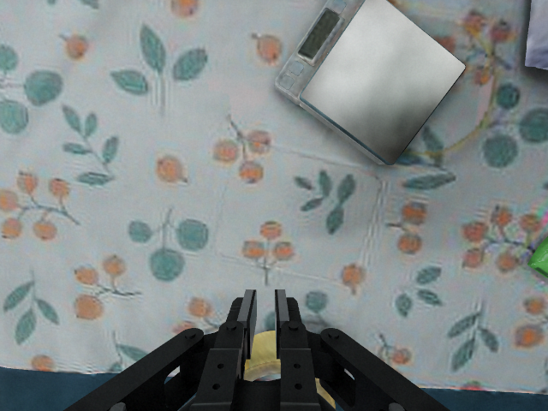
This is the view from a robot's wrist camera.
> how far do I still have to push forward to be even with the silver scale at (x=377, y=97)
2.8 inches
> What left-right shift would put the TCP in line with the surface at (x=136, y=303)?
left 5.0 inches
> How far is it, along the gripper's heading, from the fingertips to the surface at (x=136, y=303)?
3.3 inches
> Let me know the depth of the surface at (x=451, y=214).
9.8 inches
> Is the target, the silver scale at (x=377, y=97), left or right of where the fingers are?
right
> gripper pushed 1.8 inches where it points... still short of the surface at (x=424, y=331)? Reply YES or NO.
YES
> How should I move — left/right, up/down — so the gripper aims at the surface at (x=424, y=331)?
right 6.1 inches and down 3.0 inches
> Tell me the sideways offset of the surface at (x=451, y=214) relative to the end effector.
right 6.8 inches
